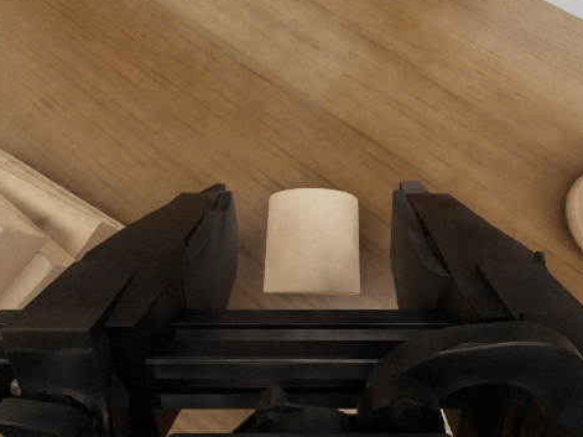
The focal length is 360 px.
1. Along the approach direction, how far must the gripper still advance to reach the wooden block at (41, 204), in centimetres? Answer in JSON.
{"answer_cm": 1.0}
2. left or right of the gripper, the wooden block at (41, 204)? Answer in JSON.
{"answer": "left"}
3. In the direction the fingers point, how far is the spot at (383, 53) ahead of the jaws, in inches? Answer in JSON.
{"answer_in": 3.2}
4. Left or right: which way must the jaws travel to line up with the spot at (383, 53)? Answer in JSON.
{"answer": "right"}
